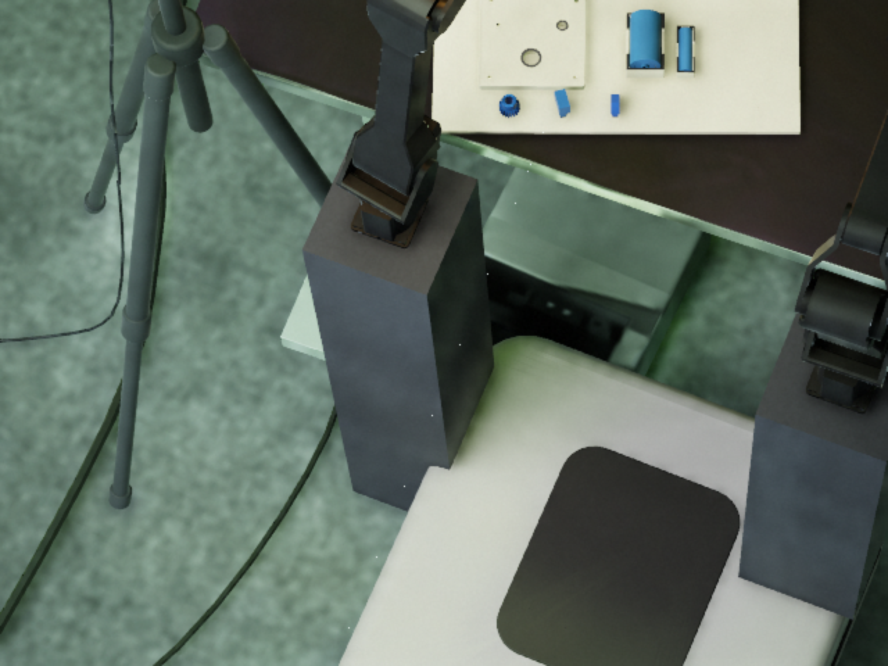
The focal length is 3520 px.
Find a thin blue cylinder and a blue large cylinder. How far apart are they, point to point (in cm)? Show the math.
Thin blue cylinder: at (686, 61), depth ≈ 368.4 cm
Blue large cylinder: at (650, 35), depth ≈ 367.8 cm
Offset across the image ≈ 4.7 cm
Depth offset = 368.4 − 367.8 = 0.6 cm
Distance = √(offset across the image² + depth offset²) = √(4.7² + 0.6²) = 4.7 cm
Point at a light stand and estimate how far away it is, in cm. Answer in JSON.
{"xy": [172, 38], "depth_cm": 357.6}
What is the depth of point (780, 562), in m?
3.955
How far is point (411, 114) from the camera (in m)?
3.468
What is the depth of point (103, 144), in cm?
455.3
